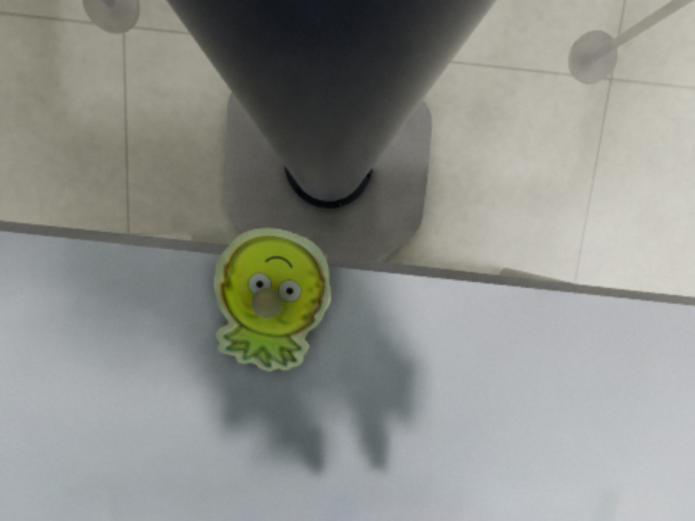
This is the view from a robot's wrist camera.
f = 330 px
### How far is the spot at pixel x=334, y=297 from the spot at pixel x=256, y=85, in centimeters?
11.3 centimeters

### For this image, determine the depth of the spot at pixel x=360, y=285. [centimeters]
14.9 centimeters

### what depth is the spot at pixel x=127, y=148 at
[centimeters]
83.7 centimeters

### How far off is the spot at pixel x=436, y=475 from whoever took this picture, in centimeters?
16.0 centimeters

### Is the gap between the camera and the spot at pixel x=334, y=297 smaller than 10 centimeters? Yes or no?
no

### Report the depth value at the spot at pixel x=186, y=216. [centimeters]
85.9 centimeters

